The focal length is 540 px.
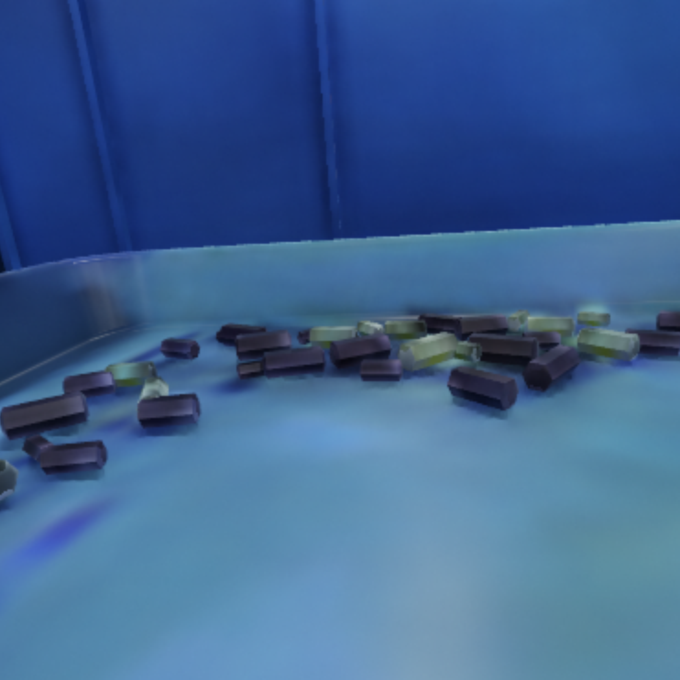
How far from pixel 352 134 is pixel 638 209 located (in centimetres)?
9.9

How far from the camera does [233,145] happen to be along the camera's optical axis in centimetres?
17.7

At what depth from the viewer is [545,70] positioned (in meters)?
0.167

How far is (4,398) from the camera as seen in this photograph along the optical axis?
104 millimetres

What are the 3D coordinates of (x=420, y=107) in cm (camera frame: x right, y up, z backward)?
(2.6, 7.4, -17.2)

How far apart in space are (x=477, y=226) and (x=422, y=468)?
0.434 feet

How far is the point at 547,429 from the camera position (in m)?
0.074

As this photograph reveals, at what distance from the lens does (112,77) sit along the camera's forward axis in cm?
17.2

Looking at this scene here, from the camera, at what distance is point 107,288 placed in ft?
0.486

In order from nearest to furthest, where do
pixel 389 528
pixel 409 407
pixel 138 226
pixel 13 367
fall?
pixel 389 528
pixel 409 407
pixel 13 367
pixel 138 226

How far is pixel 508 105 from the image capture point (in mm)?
171

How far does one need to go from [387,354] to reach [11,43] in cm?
15.8

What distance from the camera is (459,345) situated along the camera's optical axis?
0.100 metres

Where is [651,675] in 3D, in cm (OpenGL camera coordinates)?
(2.2, -2.4, -3.7)

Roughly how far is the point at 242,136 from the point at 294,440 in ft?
0.425

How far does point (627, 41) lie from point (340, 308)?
12.4cm

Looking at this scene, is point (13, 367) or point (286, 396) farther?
point (13, 367)

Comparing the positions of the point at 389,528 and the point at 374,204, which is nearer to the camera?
the point at 389,528

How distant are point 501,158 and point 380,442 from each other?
134 mm

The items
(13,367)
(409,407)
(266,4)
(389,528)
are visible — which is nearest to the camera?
(389,528)

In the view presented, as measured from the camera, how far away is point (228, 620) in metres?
0.045

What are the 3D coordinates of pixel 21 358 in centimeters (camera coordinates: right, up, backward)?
(-6.8, -0.4, -11.7)

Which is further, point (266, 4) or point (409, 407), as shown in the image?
point (266, 4)
